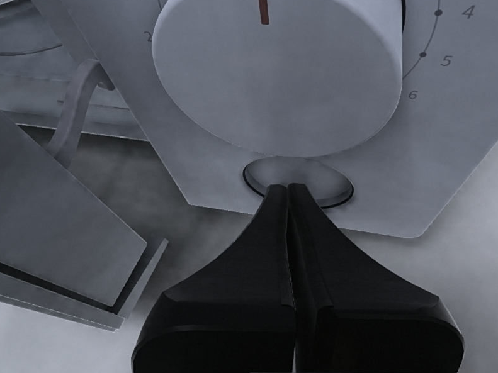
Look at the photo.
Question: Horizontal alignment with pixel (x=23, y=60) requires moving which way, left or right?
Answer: left

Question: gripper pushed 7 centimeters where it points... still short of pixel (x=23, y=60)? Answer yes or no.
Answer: No

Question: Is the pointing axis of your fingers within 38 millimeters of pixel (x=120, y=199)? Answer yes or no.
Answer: No

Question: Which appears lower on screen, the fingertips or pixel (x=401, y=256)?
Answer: Pixel (x=401, y=256)

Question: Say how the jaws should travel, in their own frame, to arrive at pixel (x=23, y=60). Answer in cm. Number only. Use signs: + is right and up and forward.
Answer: [-11.6, 4.1, 5.4]

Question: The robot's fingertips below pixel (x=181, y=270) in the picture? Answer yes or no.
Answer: No

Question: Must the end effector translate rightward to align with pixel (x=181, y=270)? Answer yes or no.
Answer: No

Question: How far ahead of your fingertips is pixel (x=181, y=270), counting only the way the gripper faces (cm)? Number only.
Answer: 0.9

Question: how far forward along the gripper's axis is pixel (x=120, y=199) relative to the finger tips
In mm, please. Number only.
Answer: 40

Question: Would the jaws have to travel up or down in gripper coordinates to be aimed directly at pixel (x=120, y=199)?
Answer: down

